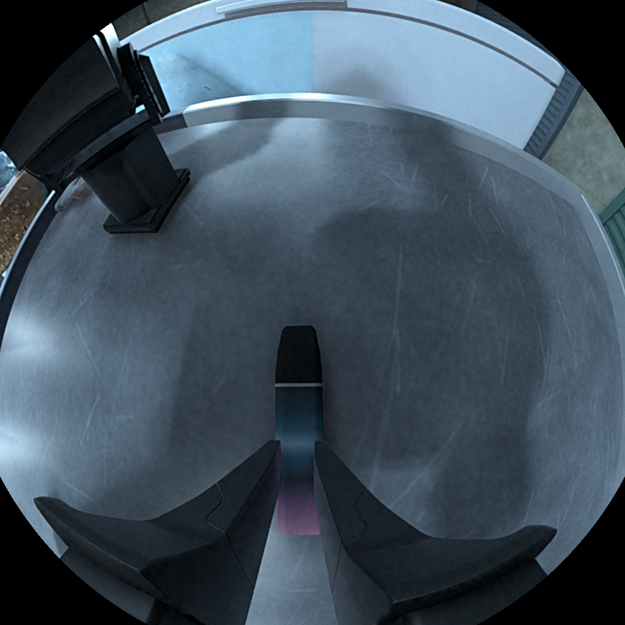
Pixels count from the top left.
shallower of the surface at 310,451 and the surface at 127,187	The surface at 310,451
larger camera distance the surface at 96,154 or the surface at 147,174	The surface at 147,174
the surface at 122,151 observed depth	88mm
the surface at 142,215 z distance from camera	137mm
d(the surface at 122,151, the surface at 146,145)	21mm
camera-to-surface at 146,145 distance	104mm
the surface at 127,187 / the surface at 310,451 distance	185mm
